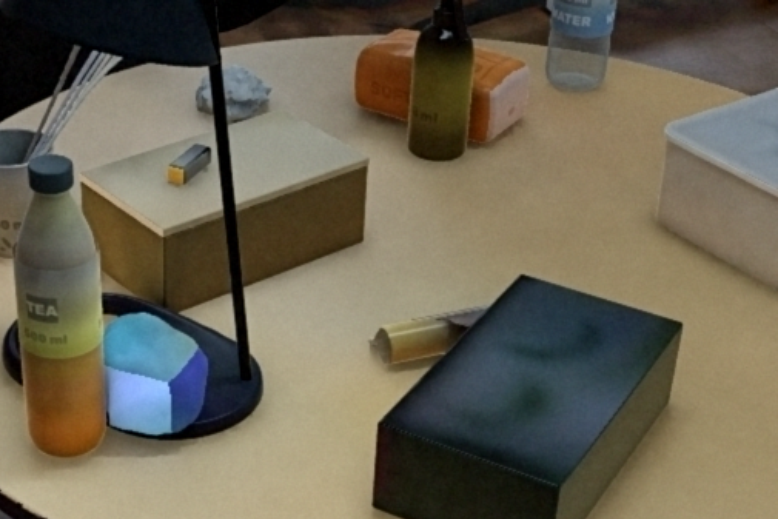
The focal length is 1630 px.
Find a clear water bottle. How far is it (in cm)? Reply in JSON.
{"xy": [572, 43], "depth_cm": 176.4}
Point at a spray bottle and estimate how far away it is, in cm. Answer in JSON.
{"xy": [438, 77], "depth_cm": 159.6}
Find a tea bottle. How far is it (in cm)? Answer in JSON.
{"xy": [65, 410], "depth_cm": 118.9}
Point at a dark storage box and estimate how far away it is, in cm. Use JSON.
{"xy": [583, 402], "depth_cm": 116.2}
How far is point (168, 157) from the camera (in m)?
1.448
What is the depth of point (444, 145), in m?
1.636
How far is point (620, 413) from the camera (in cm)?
116.3
